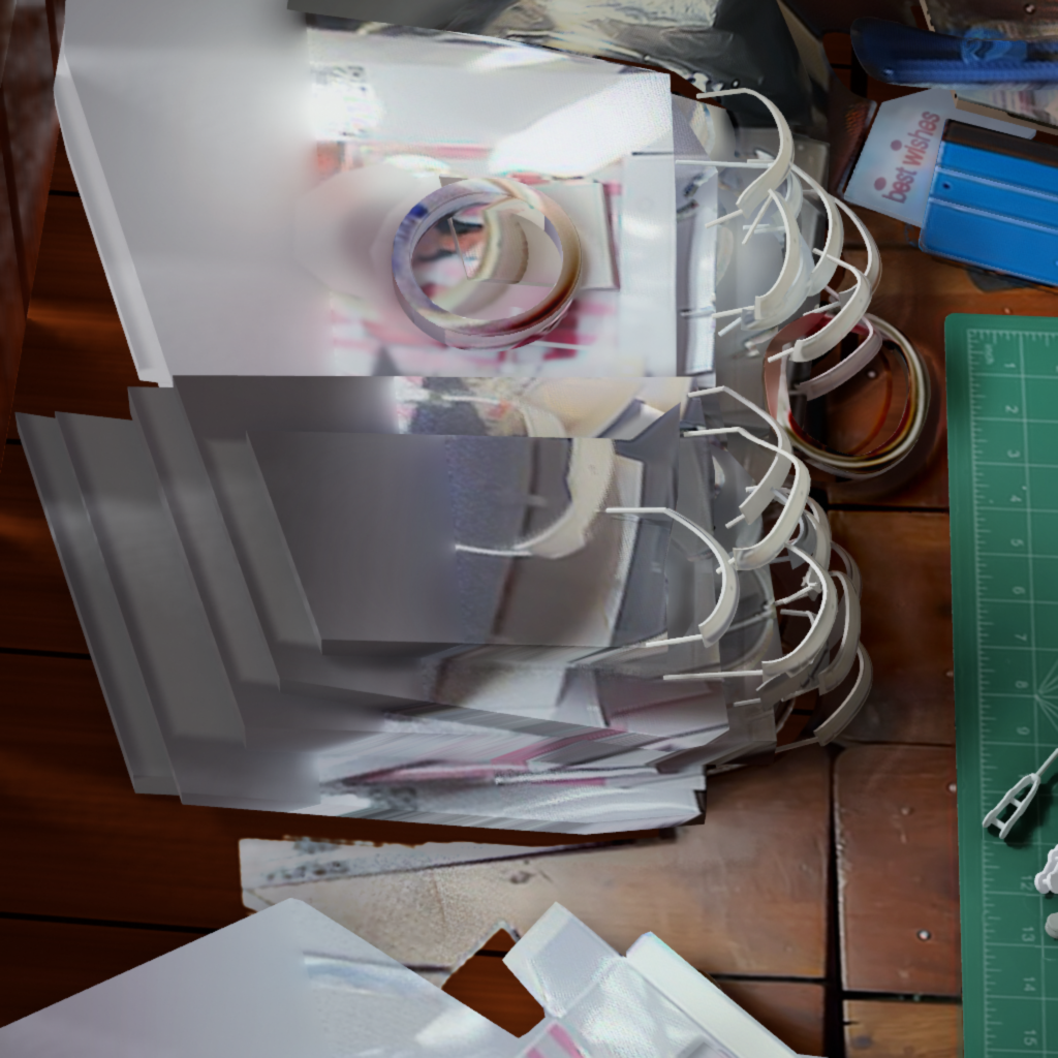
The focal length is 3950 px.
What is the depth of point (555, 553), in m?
1.75
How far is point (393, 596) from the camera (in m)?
1.74
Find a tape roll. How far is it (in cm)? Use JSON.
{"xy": [474, 338], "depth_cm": 183.9}
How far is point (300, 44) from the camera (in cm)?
194.5
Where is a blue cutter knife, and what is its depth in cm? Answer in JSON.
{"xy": [913, 51], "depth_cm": 198.2}
